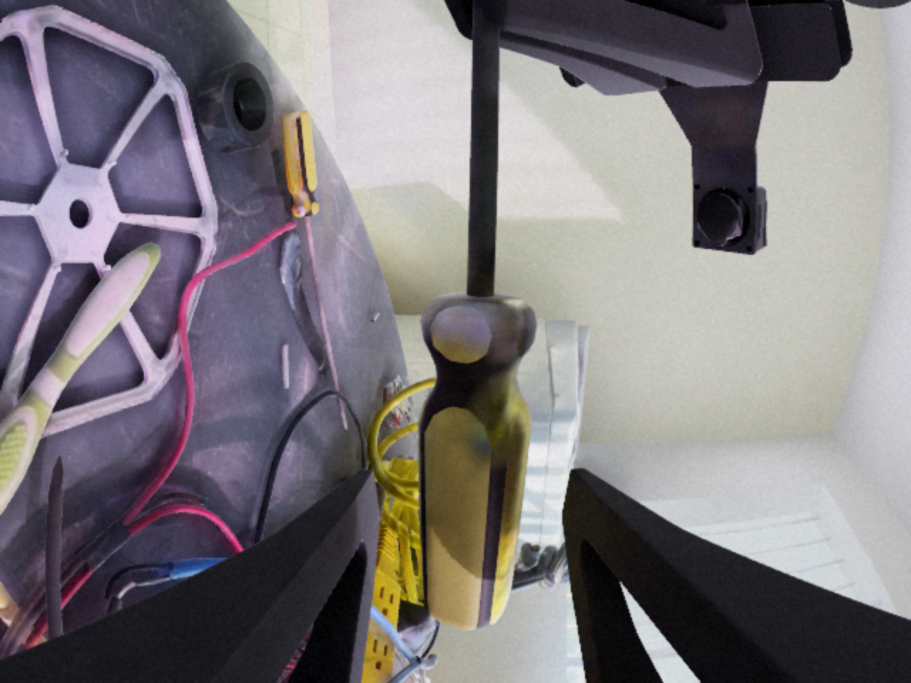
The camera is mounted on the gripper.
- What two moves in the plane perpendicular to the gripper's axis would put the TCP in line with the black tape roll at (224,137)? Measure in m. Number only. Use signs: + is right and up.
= [-0.109, +0.087]
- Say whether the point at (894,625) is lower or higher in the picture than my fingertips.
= lower
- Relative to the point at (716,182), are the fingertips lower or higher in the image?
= lower
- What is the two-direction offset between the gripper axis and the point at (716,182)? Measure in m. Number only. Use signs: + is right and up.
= [+0.090, +0.066]
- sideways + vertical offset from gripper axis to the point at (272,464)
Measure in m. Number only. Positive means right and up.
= [-0.106, -0.086]
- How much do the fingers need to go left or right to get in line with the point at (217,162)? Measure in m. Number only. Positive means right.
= -0.118
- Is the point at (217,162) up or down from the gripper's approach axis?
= up
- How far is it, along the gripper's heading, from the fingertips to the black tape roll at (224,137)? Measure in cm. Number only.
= 11.8
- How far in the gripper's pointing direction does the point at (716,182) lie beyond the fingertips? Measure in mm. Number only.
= 72
